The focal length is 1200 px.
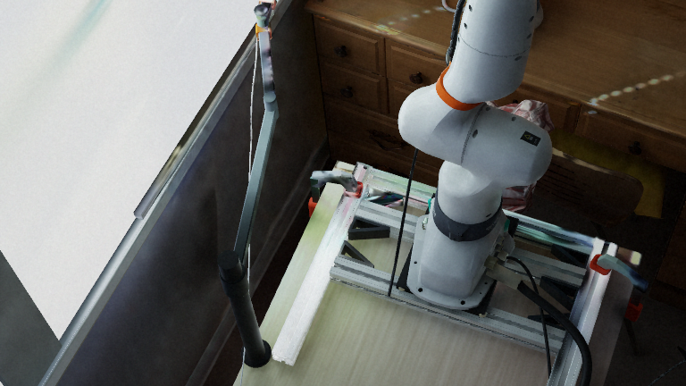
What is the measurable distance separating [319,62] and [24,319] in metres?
1.092

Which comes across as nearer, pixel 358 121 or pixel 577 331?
pixel 577 331

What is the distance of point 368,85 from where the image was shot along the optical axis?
9.044 ft

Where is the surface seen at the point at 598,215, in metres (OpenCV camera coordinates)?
(0.543, 0.048, 2.558)

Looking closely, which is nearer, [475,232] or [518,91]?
[475,232]

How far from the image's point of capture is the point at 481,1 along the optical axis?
173.8cm

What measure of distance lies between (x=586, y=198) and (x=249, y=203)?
0.822 m

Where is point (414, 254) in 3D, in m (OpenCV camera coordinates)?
(0.131, 0.112, 2.199)

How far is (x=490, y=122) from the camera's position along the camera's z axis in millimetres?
1889

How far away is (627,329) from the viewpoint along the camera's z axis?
2.851 meters

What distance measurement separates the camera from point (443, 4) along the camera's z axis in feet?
8.400

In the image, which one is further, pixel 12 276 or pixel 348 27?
pixel 348 27

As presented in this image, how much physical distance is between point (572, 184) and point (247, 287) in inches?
31.60

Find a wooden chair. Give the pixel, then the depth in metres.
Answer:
(618, 197), 2.372 metres

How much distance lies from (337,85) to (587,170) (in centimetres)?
73.0

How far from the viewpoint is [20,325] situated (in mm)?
1954

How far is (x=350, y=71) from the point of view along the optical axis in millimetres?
2748

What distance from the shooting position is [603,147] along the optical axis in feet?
8.737
